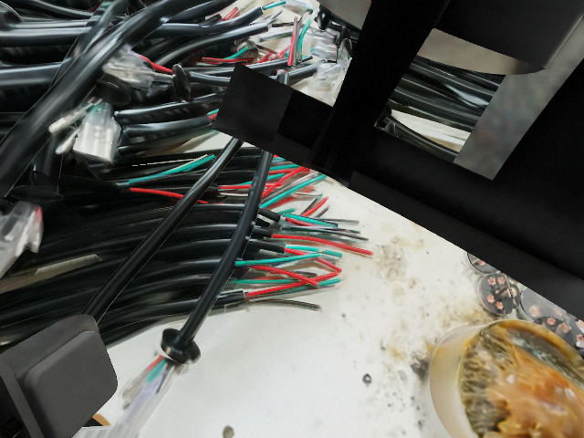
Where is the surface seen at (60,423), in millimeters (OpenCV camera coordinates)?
(-52, 46, 75)

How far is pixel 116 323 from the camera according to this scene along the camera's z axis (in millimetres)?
188

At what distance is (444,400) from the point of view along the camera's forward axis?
0.566 feet

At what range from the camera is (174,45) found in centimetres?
22.9

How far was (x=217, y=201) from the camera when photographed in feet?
0.742

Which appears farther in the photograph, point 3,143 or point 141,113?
point 141,113

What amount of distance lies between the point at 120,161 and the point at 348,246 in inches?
6.37

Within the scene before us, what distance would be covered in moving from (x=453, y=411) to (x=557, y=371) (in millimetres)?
54

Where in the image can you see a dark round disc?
(500, 293)

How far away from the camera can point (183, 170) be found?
0.231 metres

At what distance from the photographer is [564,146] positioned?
0.022m

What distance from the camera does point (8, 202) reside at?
167 mm

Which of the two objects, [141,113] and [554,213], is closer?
[554,213]

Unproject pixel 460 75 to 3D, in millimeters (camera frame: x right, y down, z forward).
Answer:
(130, -111, 258)

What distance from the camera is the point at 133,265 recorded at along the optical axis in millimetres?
185

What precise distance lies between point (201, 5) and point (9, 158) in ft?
0.578

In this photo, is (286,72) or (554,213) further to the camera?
(286,72)

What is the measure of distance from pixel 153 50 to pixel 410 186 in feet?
0.801
